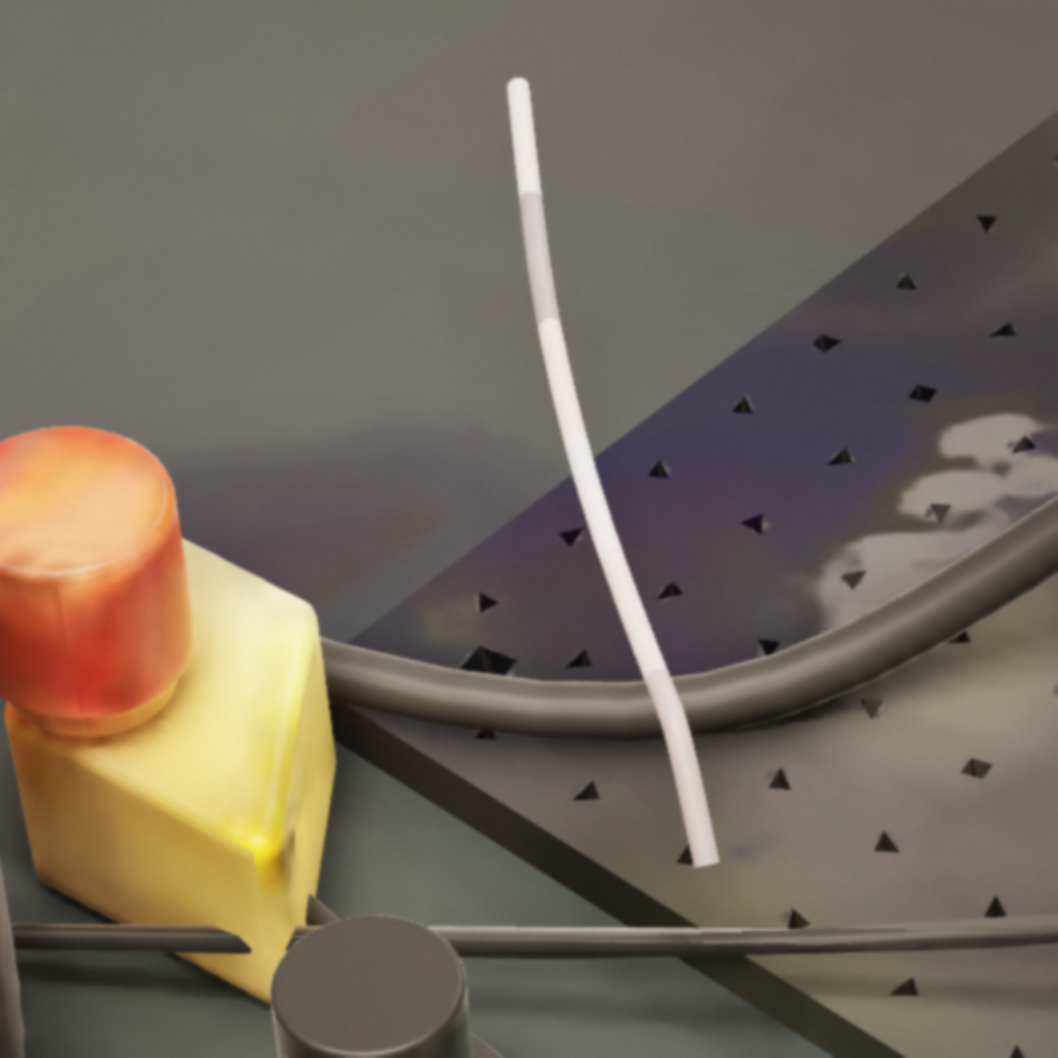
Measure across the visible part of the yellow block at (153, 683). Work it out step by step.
True span ≈ 10.3 cm
Endpoints: (103, 430), (212, 973)
Span in the image = √((212 − 103)² + (973 − 430)²) = 554 px
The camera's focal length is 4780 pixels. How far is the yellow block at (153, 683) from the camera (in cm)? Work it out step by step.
Distance = focal length × true span ÷ span in the image = 4780 × 10.3 ÷ 554 = 88.9 cm
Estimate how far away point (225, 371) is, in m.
1.01
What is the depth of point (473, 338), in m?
1.01
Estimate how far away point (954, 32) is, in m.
1.07
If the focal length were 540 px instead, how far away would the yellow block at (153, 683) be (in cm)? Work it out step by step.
Distance = focal length × true span ÷ span in the image = 540 × 10.3 ÷ 554 = 10.0 cm
